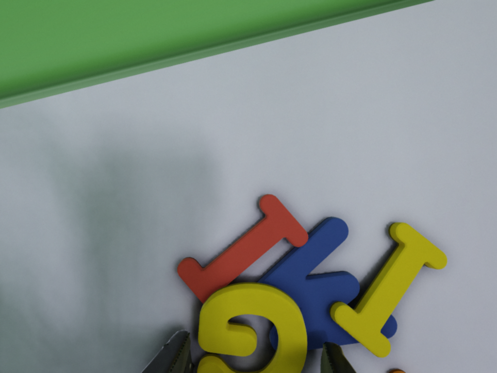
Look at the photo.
(1) hand lined up w/ the surface at <306, 318> to within 9 mm?
Solution: No.
(2) hand lined up w/ the surface at <381, 322> to within 20 mm?
Solution: No.
(3) hand lined up w/ the surface at <420, 242> to within 34 mm?
Solution: No.
(4) how far is the surface at <420, 242> in front of gripper along the direction its pointing
Solution: Around 22 mm.
(5) How far ahead of the fingertips is the surface at <306, 318>, measured along the gripper's pointing direction?
Solution: Around 7 mm.
